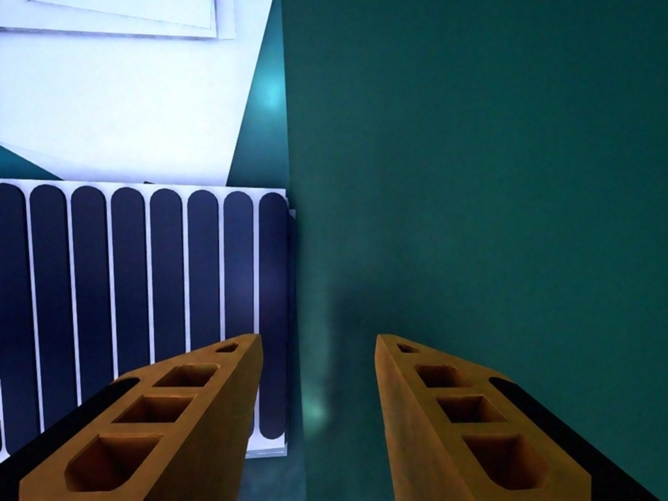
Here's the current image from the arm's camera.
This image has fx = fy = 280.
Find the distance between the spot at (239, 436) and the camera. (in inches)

Approx. 3 in.

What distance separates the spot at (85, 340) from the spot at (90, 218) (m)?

Approx. 0.05 m.

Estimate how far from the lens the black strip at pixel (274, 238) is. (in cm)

Approx. 12 cm.

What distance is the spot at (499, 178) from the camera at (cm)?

Approx. 14 cm.

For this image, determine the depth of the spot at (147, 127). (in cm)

Approx. 12 cm.

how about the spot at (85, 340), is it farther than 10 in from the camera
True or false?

False.

